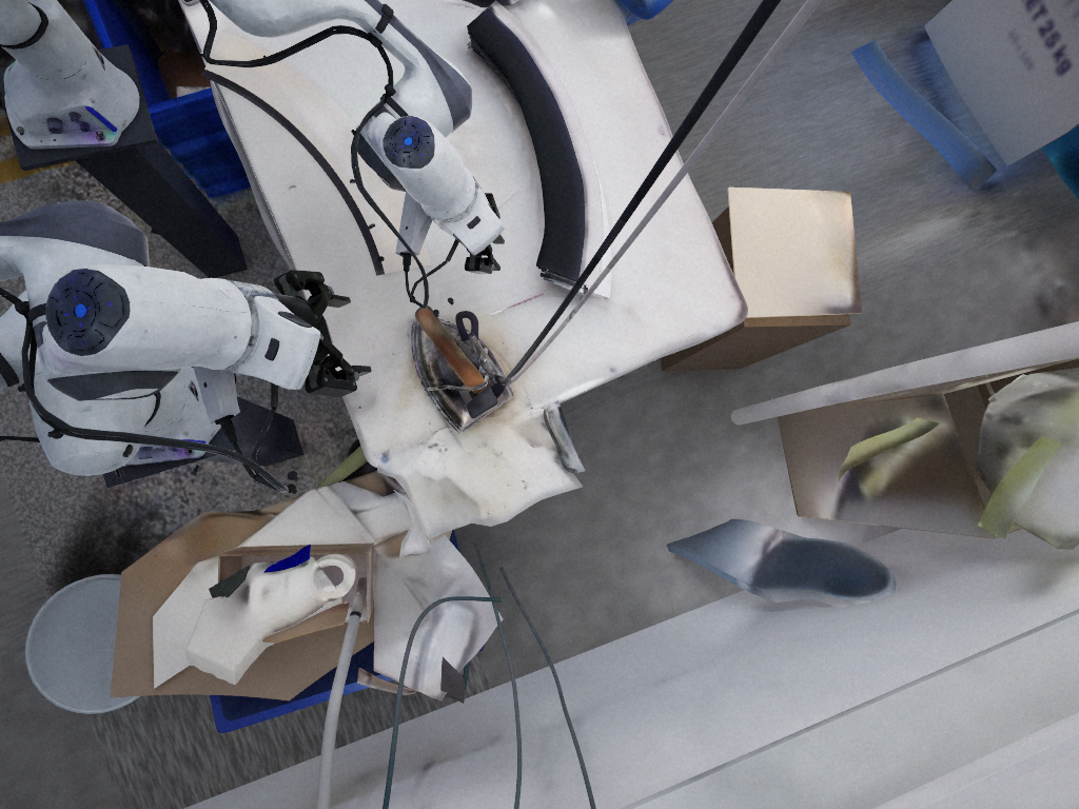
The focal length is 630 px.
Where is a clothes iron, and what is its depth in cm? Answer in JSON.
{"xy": [460, 373], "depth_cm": 109.6}
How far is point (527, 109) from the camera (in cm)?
123.6
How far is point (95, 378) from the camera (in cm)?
54.7
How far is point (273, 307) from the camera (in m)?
0.613
